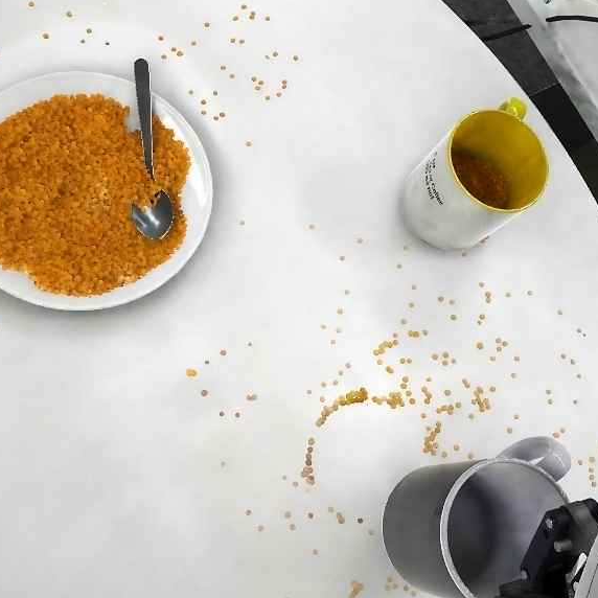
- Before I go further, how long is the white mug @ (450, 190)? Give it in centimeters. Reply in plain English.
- The longest visible dimension of the white mug @ (450, 190) is 12.1 cm.
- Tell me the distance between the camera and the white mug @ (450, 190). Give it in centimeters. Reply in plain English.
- The range from the camera to the white mug @ (450, 190) is 54.4 cm.
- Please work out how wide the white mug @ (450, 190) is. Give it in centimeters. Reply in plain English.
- The estimated width of the white mug @ (450, 190) is 7.9 cm.
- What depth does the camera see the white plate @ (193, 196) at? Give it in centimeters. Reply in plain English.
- From where the picture was taken, the white plate @ (193, 196) is about 57.1 cm away.
